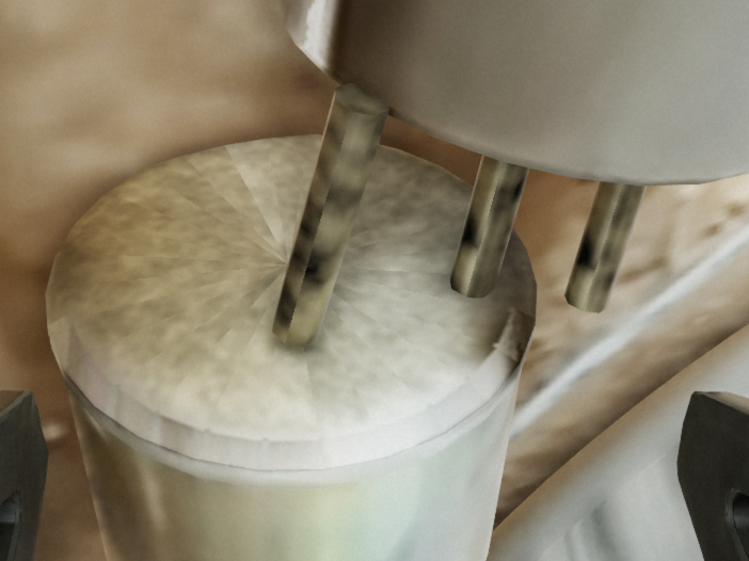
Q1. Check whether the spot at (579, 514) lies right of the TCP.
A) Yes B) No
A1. A

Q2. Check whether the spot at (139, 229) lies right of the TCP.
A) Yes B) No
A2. B

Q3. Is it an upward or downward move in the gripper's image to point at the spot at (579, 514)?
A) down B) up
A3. A

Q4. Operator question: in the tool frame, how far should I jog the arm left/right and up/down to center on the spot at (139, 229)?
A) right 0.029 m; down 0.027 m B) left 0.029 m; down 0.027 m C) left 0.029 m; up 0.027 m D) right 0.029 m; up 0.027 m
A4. C

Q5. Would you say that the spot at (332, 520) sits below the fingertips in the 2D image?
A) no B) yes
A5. B

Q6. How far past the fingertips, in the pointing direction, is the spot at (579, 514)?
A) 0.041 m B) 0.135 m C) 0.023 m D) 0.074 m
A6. A

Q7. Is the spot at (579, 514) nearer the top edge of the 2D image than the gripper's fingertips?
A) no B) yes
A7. A

